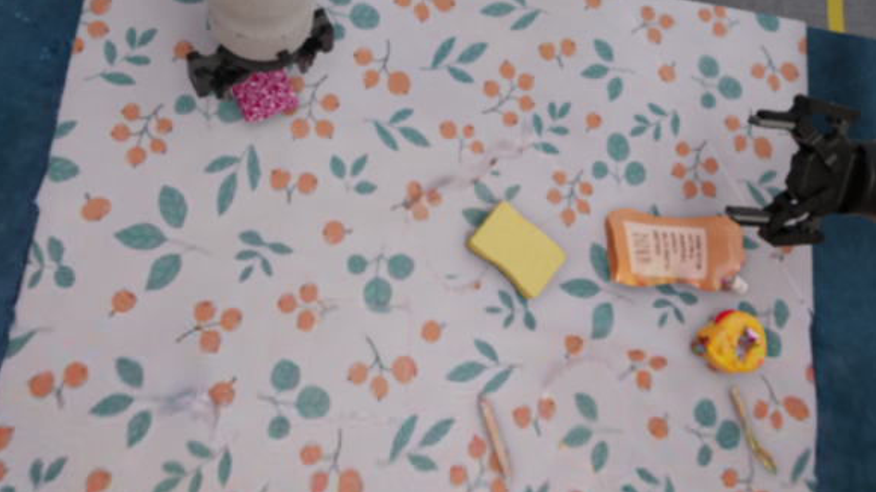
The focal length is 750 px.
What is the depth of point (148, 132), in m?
0.797
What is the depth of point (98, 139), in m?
0.783
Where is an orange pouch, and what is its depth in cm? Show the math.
Pixel: (700, 249)
Opposite edges: (671, 283), (677, 218)
Apparent size = √((677 - 671)² + (283 - 218)²) = 65 px
Physical size ≈ 8.3 cm
Depth = focal length · physical size / apparent size = 750 · 8.3 / 65 = 95.8 cm
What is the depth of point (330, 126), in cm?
84.9
